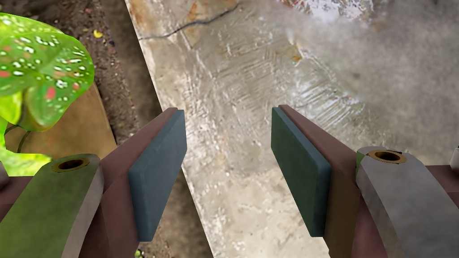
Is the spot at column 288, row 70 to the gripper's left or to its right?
That's right.
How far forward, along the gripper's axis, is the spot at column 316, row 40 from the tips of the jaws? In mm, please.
253 mm more.
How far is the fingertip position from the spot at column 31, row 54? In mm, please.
It measures 187 mm.
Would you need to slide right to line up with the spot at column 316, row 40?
yes
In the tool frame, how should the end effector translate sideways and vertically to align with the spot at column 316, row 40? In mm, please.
It's 121 mm right and 45 mm up.
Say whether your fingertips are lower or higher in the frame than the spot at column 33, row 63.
In the frame, the fingertips appear lower than the spot at column 33, row 63.
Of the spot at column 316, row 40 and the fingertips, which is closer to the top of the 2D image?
The spot at column 316, row 40 is nearer the top of the 2D image than the fingertips.
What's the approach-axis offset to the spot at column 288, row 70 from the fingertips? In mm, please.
Close to 236 mm.
